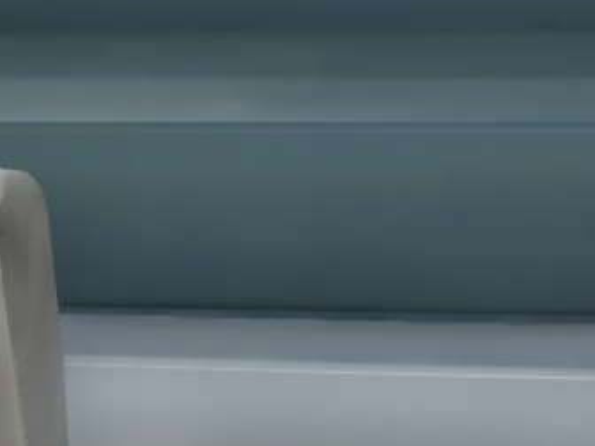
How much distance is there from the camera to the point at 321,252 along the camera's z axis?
0.181 meters

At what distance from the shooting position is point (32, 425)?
0.119 meters

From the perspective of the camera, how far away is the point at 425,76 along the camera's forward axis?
214 mm

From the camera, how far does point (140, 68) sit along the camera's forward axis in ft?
0.760

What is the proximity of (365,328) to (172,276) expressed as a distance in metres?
0.019

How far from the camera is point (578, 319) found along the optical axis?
0.181 metres

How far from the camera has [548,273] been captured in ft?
0.579

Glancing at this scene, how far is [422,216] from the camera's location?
17.8cm

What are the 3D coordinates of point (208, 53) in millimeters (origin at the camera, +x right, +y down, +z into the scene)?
(-11, -21, 246)

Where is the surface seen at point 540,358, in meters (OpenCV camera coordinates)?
(0.021, 0.012, 0.168)

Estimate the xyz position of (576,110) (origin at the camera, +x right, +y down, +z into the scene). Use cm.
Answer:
(2.6, -1.1, 18.2)

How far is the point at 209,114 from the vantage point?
0.187 metres

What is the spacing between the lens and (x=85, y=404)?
17.4 cm
